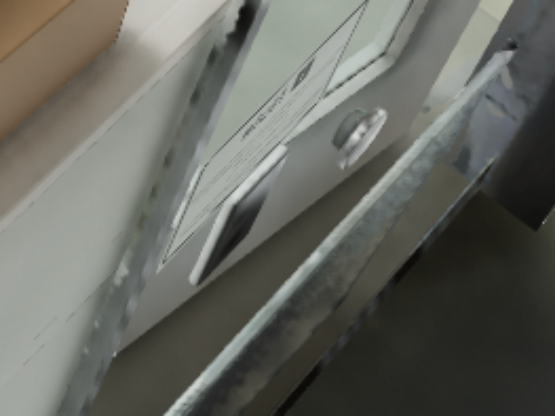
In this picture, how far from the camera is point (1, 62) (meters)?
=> 1.25 m.
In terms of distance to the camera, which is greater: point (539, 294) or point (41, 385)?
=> Point (539, 294) is deeper.
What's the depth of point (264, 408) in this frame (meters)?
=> About 3.15 m.
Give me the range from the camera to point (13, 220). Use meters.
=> It's about 1.34 m away.
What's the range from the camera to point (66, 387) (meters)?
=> Approximately 1.79 m.
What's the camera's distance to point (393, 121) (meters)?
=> Point (393, 121) sits about 3.33 m away.
